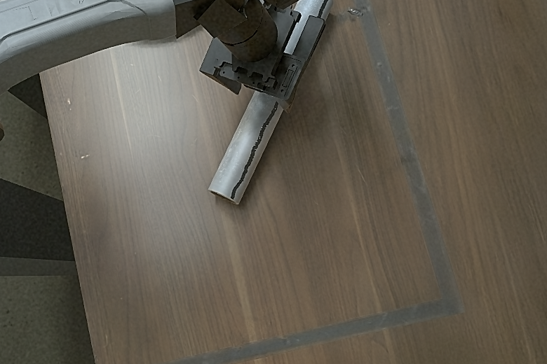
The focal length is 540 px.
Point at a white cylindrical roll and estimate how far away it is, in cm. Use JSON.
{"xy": [262, 124], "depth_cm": 70.9}
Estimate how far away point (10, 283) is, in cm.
166.2
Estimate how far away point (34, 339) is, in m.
1.639
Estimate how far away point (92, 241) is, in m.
0.760
